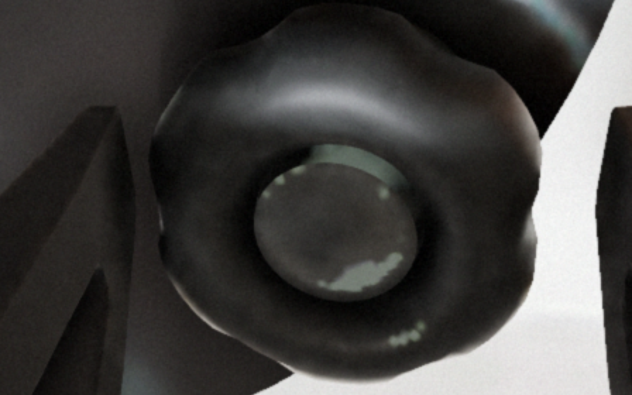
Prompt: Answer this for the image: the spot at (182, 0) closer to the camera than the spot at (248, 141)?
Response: No

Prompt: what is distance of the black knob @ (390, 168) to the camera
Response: About 10.7 cm

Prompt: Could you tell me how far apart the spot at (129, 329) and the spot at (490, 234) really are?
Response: About 6.2 cm

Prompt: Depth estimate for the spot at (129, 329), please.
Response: About 15.3 cm

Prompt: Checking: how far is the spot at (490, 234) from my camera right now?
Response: About 10.5 cm

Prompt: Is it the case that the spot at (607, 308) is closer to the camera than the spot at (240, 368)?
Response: Yes

